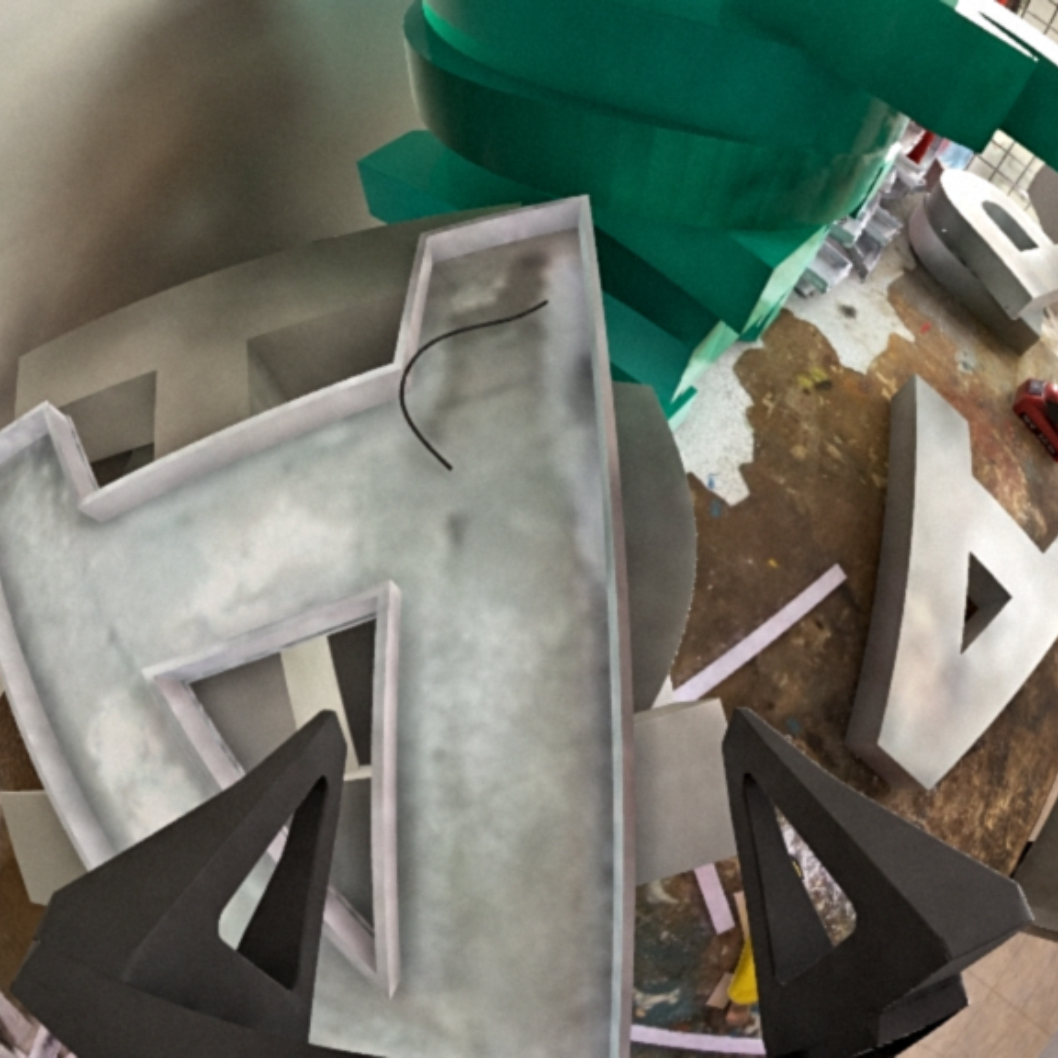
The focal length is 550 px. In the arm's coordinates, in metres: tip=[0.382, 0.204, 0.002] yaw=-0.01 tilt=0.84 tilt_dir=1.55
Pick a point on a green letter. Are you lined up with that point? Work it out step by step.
Green letter: pixel (742, 175)
Spot straight below the gripper: (532, 729)
Gap right in the picture ~ 0.093 m
Gap up in the picture ~ 0.215 m
Picture right, in the arm's axes = (cos(yaw), sin(yaw)) = (cos(-0.01), sin(-0.01)) = (1.000, -0.010)
Picture up, in the arm's axes = (-sin(yaw), cos(yaw)) = (0.010, 1.000)
Move = gap right * picture right + gap up * picture up = 0.093 * (1.000, -0.010) + 0.215 * (0.010, 1.000) = (0.095, 0.214) m
Goal = tip + move = (0.382, 0.204) + (0.095, 0.214) = (0.477, 0.418) m
Distance to move = sqrt(0.095**2 + 0.214**2) = 0.234 m
Lined up (within 0.02 m)? 0.234 >= 0.02, so no
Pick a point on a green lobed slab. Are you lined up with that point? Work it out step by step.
Green lobed slab: pixel (915, 65)
Spot straight below the gripper: (532, 729)
Gap right in the picture ~ 0.127 m
Gap up in the picture ~ 0.185 m
Picture right, in the arm's axes = (cos(yaw), sin(yaw)) = (cos(-0.01), sin(-0.01)) = (1.000, -0.010)
Picture up, in the arm's axes = (-sin(yaw), cos(yaw)) = (0.010, 1.000)
Move = gap right * picture right + gap up * picture up = 0.127 * (1.000, -0.010) + 0.185 * (0.010, 1.000) = (0.129, 0.184) m
Goal = tip + move = (0.382, 0.204) + (0.129, 0.184) = (0.511, 0.388) m
Distance to move = sqrt(0.129**2 + 0.184**2) = 0.225 m
Lined up (within 0.02 m)? 0.225 >= 0.02, so no
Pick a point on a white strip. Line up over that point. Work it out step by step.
White strip: pixel (827, 583)
Spot straight below the gripper: (532, 729)
Gap right in the picture ~ 0.260 m
Gap up in the picture ~ 0.101 m
Picture right, in the arm's axes = (cos(yaw), sin(yaw)) = (cos(-0.01), sin(-0.01)) = (1.000, -0.010)
Picture up, in the arm's axes = (-sin(yaw), cos(yaw)) = (0.010, 1.000)
Move = gap right * picture right + gap up * picture up = 0.260 * (1.000, -0.010) + 0.101 * (0.010, 1.000) = (0.261, 0.098) m
Goal = tip + move = (0.382, 0.204) + (0.261, 0.098) = (0.643, 0.302) m
Distance to move = sqrt(0.261**2 + 0.098**2) = 0.279 m
Lined up already (within 0.02 m)? 0.279 >= 0.02, so no
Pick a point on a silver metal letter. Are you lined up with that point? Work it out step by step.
Silver metal letter: pixel (952, 667)
Spot straight below the gripper: (532, 729)
Gap right in the picture ~ 0.354 m
Gap up in the picture ~ 0.012 m
Picture right, in the arm's axes = (cos(yaw), sin(yaw)) = (cos(-0.01), sin(-0.01)) = (1.000, -0.010)
Picture up, in the arm's axes = (-sin(yaw), cos(yaw)) = (0.010, 1.000)
Move = gap right * picture right + gap up * picture up = 0.354 * (1.000, -0.010) + 0.012 * (0.010, 1.000) = (0.354, 0.008) m
Goal = tip + move = (0.382, 0.204) + (0.354, 0.008) = (0.736, 0.212) m
Distance to move = sqrt(0.354**2 + 0.008**2) = 0.354 m
Lined up (within 0.02 m)? 0.354 >= 0.02, so no
